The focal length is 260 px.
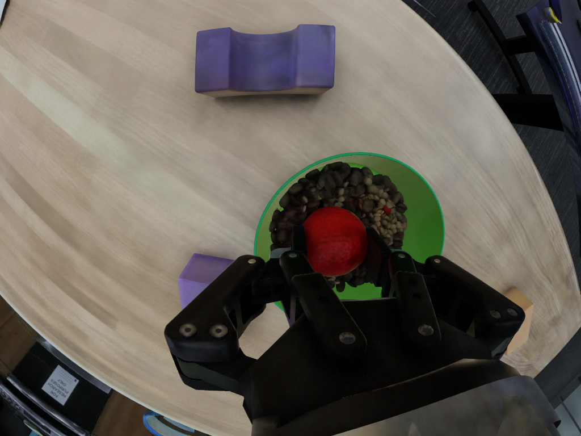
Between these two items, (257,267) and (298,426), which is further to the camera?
(257,267)

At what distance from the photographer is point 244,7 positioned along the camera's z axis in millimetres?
140

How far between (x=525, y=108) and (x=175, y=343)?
84.4 cm

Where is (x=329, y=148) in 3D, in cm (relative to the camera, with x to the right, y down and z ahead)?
(2.7, -4.8, 17.7)

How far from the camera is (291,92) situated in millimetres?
152

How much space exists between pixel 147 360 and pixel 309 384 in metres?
0.300

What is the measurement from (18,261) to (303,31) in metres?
0.414

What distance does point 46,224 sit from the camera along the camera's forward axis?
0.195m

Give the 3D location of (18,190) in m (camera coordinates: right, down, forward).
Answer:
(-0.303, -0.031, 0.181)

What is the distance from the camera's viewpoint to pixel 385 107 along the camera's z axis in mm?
166

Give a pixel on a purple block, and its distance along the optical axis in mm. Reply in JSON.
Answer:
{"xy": [229, 69], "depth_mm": 124}

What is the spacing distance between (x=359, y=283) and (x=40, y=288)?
0.387 meters

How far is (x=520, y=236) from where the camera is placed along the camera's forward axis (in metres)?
0.204

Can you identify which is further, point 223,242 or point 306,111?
point 223,242

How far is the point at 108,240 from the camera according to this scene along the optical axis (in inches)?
7.93

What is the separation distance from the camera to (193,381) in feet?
0.242

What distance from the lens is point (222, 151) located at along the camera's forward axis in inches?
6.97

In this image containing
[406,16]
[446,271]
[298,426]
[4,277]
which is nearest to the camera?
[298,426]
